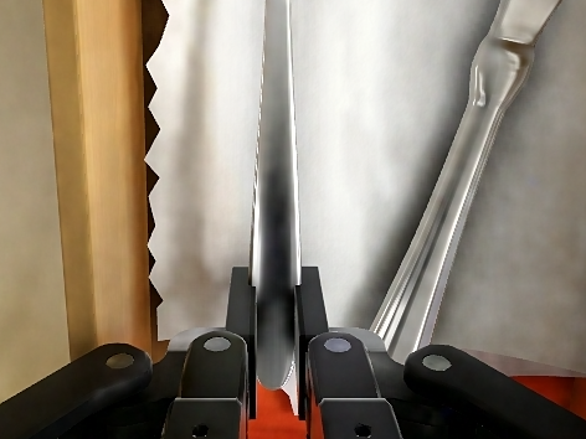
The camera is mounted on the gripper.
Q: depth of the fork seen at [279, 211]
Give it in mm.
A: Depth: 146 millimeters.
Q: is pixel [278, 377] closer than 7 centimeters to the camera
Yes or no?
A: No
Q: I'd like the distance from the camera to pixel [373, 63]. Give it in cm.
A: Roughly 16.1 centimeters.
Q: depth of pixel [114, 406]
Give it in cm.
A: Looks like 11.2 centimeters.
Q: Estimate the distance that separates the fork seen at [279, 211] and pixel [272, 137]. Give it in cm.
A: They're about 1.8 centimeters apart.
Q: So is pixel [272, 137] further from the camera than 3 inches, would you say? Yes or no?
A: Yes
